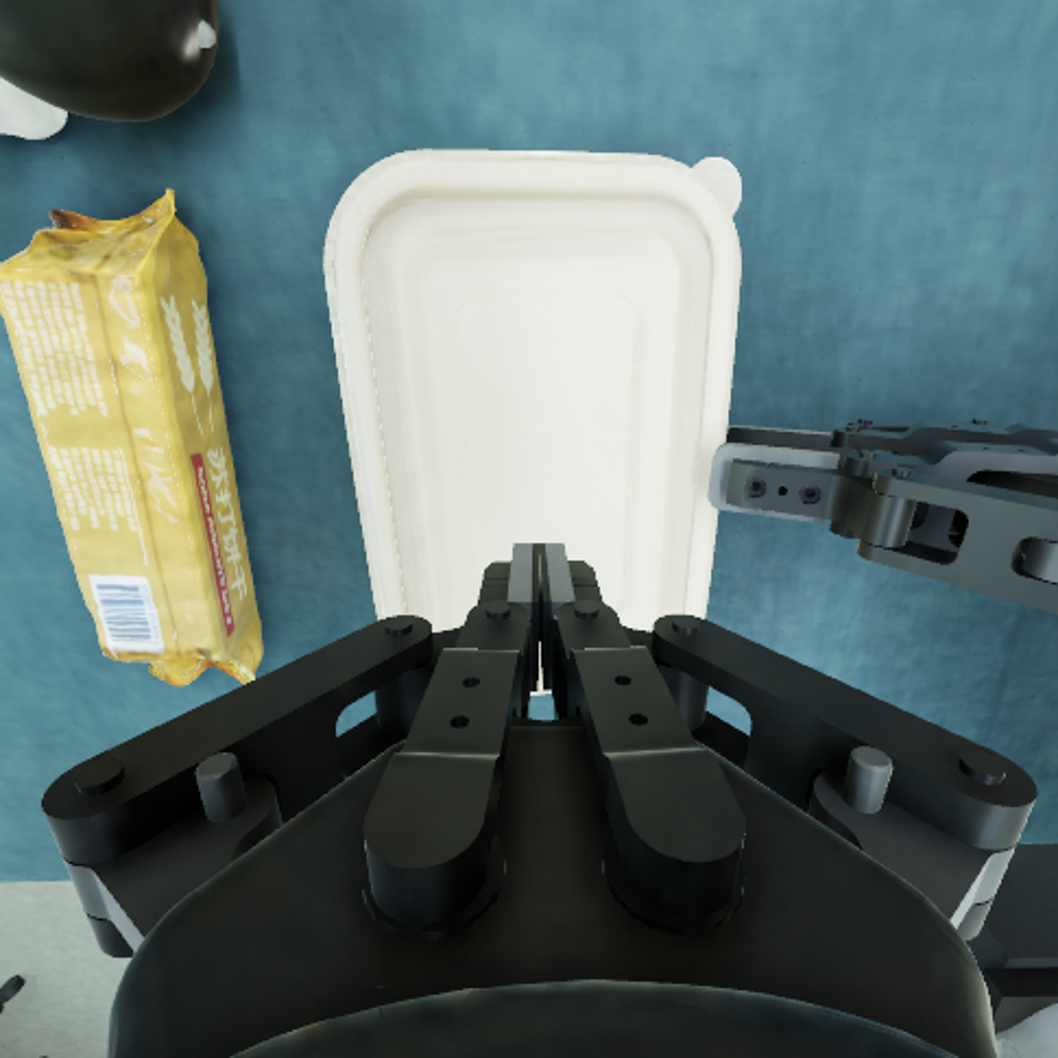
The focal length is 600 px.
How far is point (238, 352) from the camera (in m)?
0.248
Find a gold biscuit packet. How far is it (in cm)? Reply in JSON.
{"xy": [158, 443], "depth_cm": 21.2}
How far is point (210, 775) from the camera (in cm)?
7.5
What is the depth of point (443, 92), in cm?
21.4
